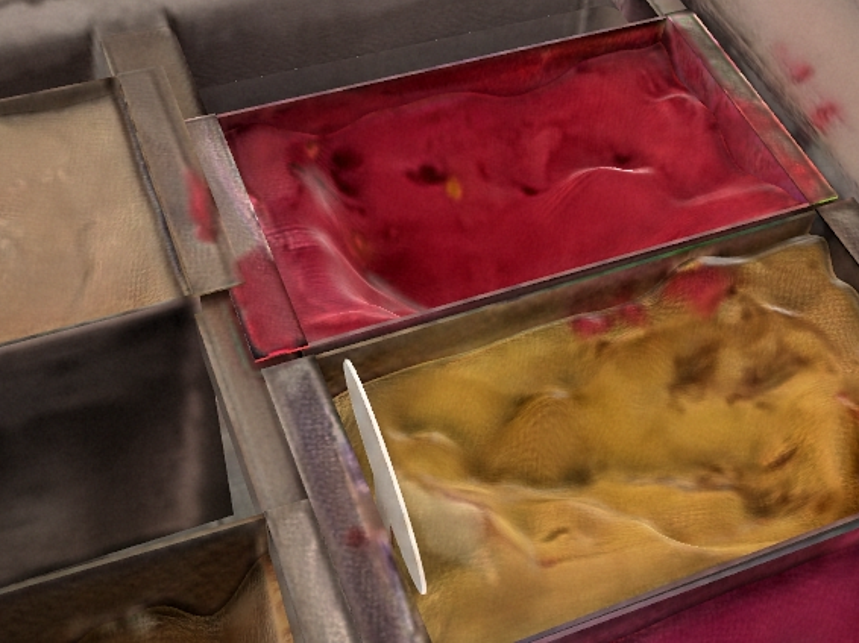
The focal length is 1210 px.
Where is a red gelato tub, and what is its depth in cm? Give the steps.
Pixel: (595, 132)
Endpoints: (230, 242), (766, 104)
Size in pixels = √((766 − 230)² + (242 − 104)²) = 553 px
Real size ≈ 22.1 cm
Distance = focal length × real size ÷ size in pixels = 1210 × 22.1 ÷ 553 = 48.4 cm
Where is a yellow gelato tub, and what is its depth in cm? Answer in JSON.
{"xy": [627, 369], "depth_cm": 43.6}
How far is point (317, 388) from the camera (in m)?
0.397
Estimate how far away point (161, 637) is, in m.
0.390
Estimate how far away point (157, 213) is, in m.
0.442
